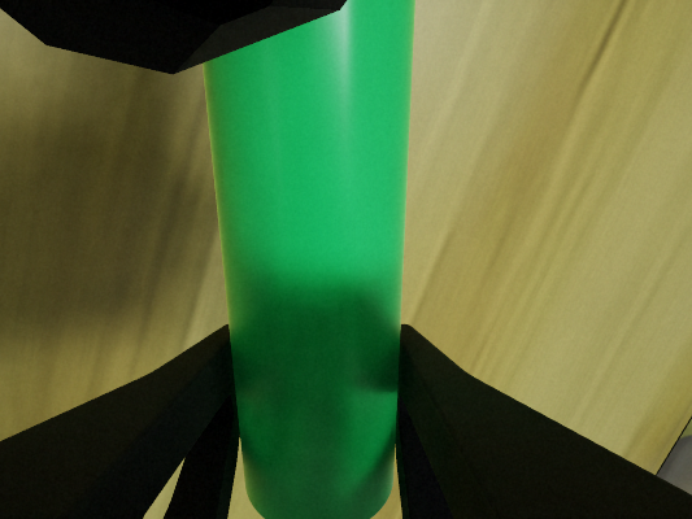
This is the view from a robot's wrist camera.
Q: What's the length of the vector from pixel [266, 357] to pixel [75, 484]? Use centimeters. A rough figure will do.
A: 5
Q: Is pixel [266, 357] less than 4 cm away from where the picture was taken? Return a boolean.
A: false
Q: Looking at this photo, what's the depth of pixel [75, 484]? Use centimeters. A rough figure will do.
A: 6
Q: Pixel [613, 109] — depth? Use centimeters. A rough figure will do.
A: 24
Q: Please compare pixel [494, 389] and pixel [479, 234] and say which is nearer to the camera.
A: pixel [494, 389]
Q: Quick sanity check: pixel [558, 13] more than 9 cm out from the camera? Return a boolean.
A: true
